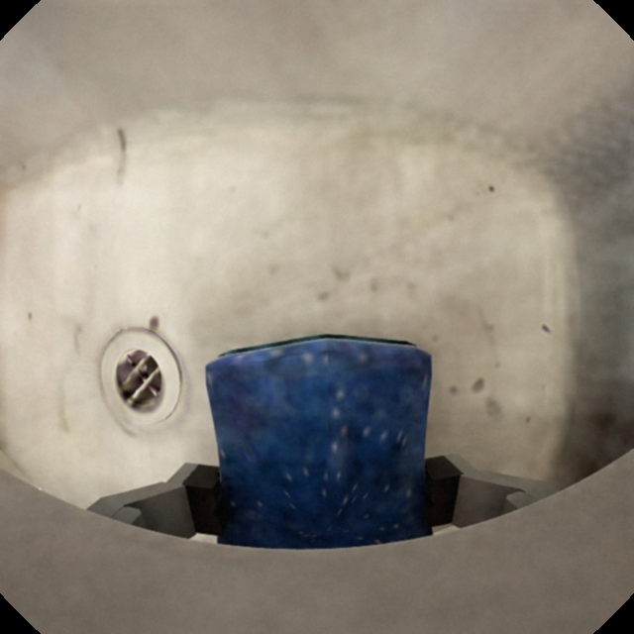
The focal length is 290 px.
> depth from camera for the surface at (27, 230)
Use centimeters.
~11.8 centimeters.
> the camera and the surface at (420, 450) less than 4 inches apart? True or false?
True.
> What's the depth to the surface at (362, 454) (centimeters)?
~6.9 centimeters.
